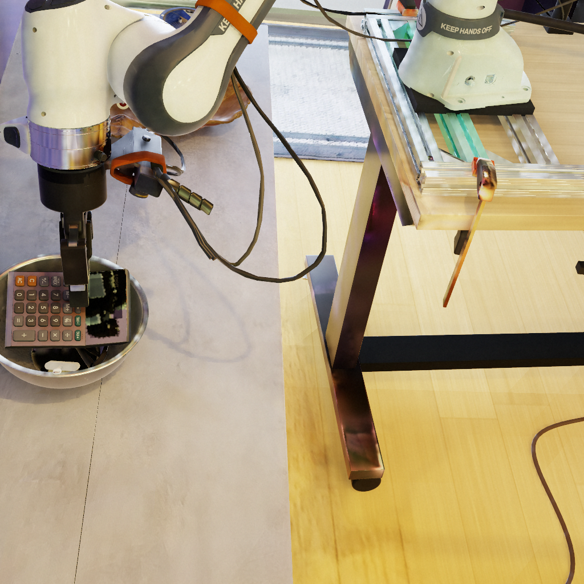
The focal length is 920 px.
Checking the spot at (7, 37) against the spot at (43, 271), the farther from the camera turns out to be the spot at (7, 37).
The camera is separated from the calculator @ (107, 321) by 1.10 m.
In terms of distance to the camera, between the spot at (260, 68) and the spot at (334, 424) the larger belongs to the spot at (334, 424).
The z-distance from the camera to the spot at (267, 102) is 1.57 m.
